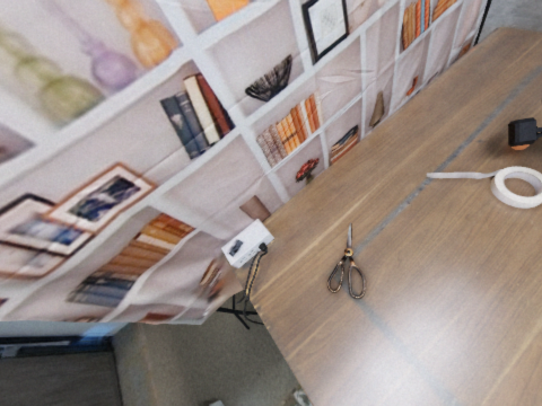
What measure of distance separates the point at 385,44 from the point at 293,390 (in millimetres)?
1568

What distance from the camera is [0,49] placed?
0.237 metres

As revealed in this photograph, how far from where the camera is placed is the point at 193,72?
0.336 meters

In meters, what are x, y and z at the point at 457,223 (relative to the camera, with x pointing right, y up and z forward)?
(0.495, -0.054, 0.495)

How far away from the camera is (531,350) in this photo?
34.5 cm

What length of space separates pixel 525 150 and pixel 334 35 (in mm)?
639

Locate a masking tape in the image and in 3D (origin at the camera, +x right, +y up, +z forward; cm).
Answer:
[538,177], at (69.0, 6.6, 45.4)

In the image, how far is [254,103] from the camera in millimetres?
418

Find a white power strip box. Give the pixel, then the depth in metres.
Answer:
[250, 243], 0.637 metres

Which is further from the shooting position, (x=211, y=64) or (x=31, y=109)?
(x=211, y=64)

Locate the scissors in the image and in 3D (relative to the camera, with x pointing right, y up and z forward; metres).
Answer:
(351, 261), at (0.220, -0.152, 0.539)

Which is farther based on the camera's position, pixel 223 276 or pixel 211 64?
pixel 223 276

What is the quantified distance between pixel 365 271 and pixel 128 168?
0.540 m

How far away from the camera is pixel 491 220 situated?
469mm

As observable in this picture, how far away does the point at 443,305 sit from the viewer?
43.0cm

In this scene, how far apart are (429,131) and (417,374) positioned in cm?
69.7

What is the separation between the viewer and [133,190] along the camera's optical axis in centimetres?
39.2

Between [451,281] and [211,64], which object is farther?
[451,281]

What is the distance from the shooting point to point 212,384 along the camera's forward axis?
4.320ft

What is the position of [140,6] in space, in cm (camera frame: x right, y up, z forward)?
(-14.2, 22.3, 26.8)
